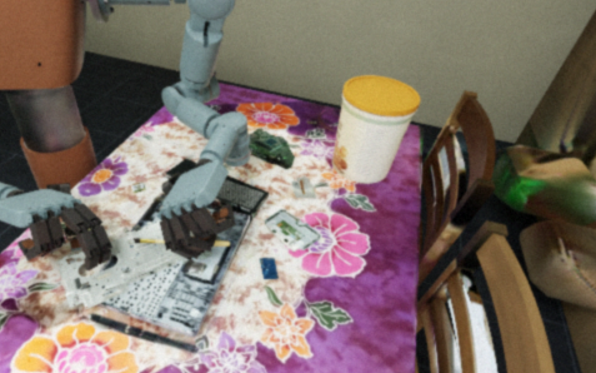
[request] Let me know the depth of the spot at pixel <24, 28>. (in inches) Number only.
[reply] 26.5
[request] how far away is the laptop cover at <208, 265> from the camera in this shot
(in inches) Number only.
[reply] 29.5
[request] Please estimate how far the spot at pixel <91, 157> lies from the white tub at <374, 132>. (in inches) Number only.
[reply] 28.0
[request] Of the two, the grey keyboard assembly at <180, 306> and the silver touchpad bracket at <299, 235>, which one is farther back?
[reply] silver touchpad bracket
